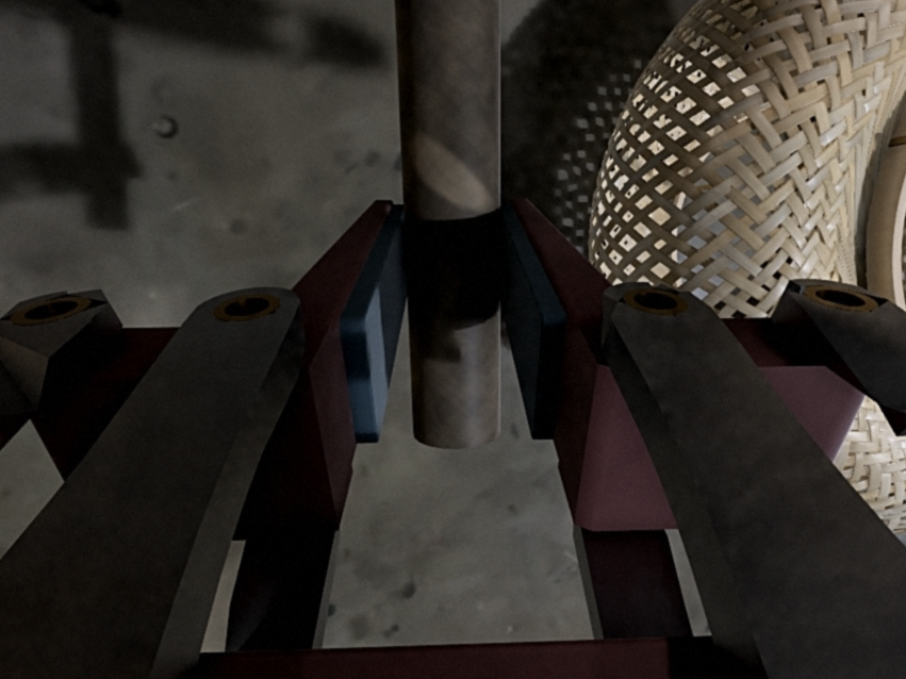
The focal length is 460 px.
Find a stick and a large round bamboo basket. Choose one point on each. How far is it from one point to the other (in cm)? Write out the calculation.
Stick: at (464, 87), depth ≈ 9.2 cm
Large round bamboo basket: at (882, 149), depth ≈ 23.7 cm
Difference across the image ≈ 21.8 cm
Depth difference = 23.7 − 9.2 = 14.5 cm
Distance = √(difference across the image² + depth difference²) = √(21.8² + 14.5²) = 26.2 cm
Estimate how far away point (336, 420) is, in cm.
5.3
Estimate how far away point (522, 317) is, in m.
0.07
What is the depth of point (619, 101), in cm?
39.0
